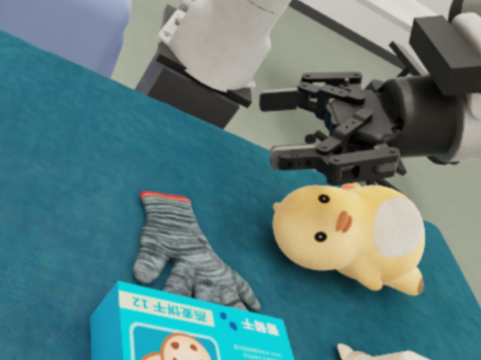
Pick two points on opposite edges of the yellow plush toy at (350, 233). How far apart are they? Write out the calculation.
True size ≈ 17.8 cm
Edge pixels: (272, 224), (424, 243)
Size in the image = √((424 - 272)² + (243 - 224)²) = 153 px
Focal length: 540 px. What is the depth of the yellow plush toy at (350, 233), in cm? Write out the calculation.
Depth = focal length · true size / size in the image = 540 · 17.8 / 153 = 62.8 cm
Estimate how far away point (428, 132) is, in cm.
46.7
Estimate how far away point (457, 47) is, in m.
0.44
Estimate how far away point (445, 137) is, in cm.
46.9
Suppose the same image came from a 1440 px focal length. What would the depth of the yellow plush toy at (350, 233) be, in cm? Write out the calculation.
Depth = focal length · true size / size in the image = 1440 · 17.8 / 153 = 167.5 cm
